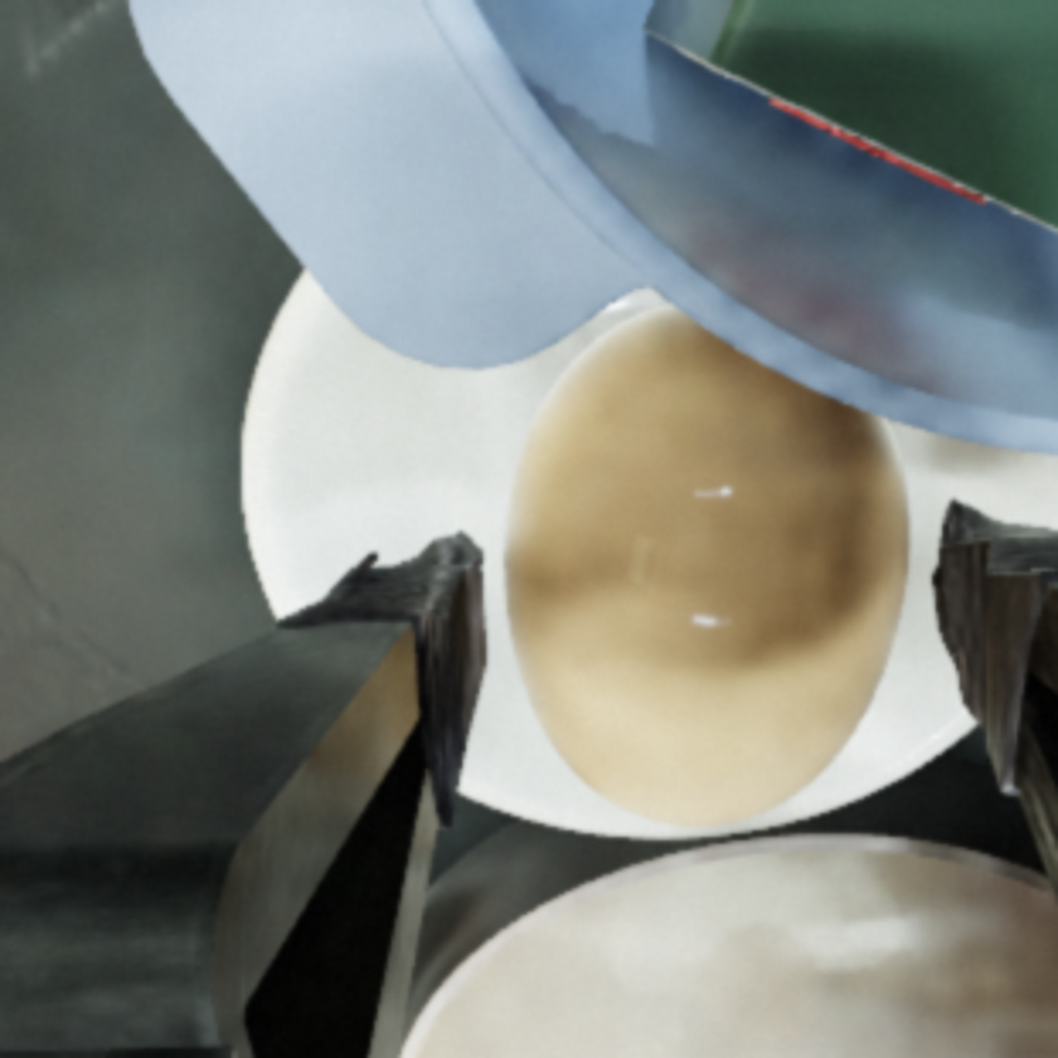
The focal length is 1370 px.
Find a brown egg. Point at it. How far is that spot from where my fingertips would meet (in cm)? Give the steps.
Where the fingertips would meet: pixel (704, 550), depth ≈ 14.8 cm
Brown egg: pixel (658, 471), depth ≈ 12.2 cm
Forward = object depth - fingertip depth = 12.2 - 14.8 = -2.6 cm
Right of the fingertips ≈ -0.5 cm
Down from the fingertips ≈ -0.7 cm
Total distance = √(forward² + right² + down²) = √((-2.6)² + (-0.5)² + (-0.7)²) = 2.7 cm
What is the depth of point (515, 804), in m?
0.180
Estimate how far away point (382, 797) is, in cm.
12.3
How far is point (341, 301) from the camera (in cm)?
9.7
